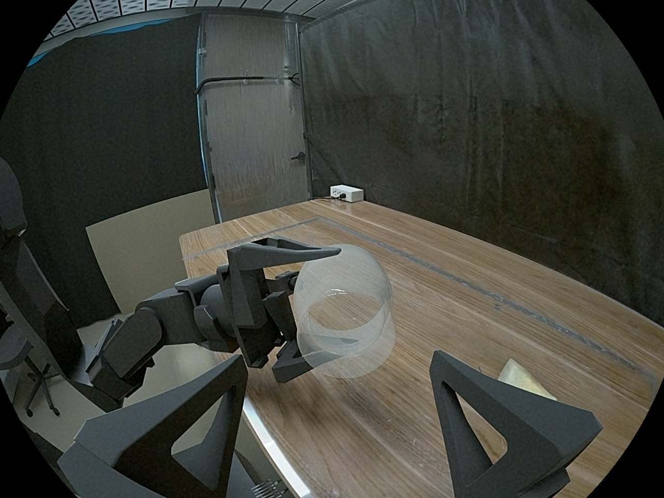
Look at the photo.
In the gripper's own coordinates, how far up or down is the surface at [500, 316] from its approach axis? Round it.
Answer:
The gripper's vertical error to the surface at [500, 316], expressed in its own frame, is 0.15 meters down.
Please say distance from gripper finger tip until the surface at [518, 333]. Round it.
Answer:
Distance is 0.39 meters.
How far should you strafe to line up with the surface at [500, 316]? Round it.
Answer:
0.30 meters right to line up with the surface at [500, 316].
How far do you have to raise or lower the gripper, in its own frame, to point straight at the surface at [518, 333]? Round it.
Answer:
The up/down offset of the surface at [518, 333] from the tool axis, in the gripper's own frame, is 0.16 meters down.
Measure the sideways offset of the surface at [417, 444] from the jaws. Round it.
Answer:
0.09 meters right, approximately.
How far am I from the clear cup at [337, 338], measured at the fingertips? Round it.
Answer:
0.03 meters in a straight line.
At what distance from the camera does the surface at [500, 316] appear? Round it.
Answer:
Depth: 0.36 meters.
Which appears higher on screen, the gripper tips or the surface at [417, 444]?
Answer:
The gripper tips are higher in the picture.
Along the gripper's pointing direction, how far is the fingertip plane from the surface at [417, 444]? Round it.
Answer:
About 0.04 meters along the axis.
